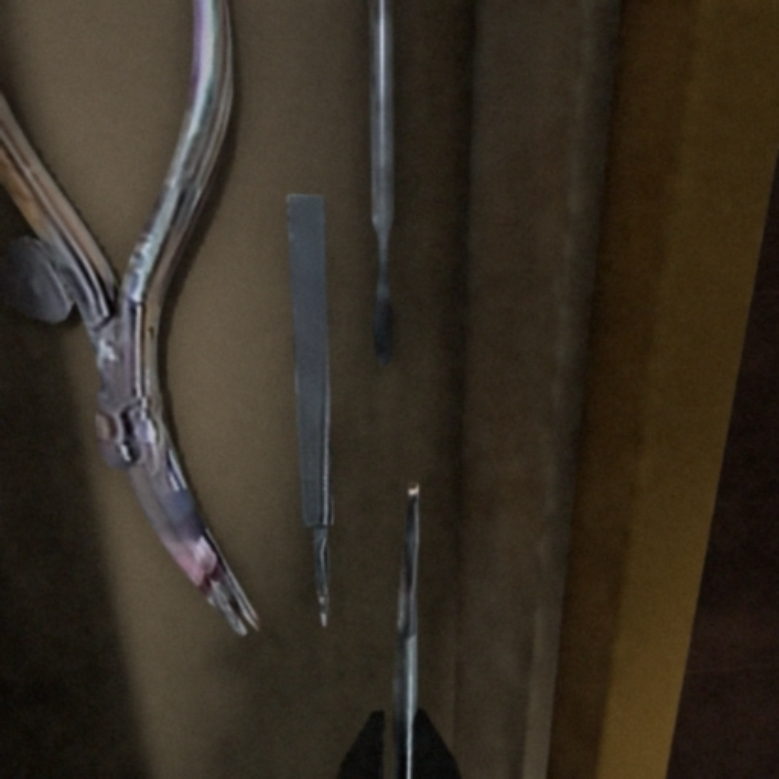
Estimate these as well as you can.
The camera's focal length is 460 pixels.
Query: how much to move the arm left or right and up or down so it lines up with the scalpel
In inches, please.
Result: 1.0 inches left / 1.9 inches up
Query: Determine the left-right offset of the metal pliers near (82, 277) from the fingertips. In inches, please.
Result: 3.1 inches left
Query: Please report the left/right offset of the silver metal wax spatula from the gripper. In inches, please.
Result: 0.2 inches left
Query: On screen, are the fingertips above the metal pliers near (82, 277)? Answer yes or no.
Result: no
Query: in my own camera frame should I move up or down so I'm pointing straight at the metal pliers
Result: up
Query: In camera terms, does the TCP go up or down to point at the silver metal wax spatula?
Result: up
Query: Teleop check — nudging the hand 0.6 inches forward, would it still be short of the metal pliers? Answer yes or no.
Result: yes
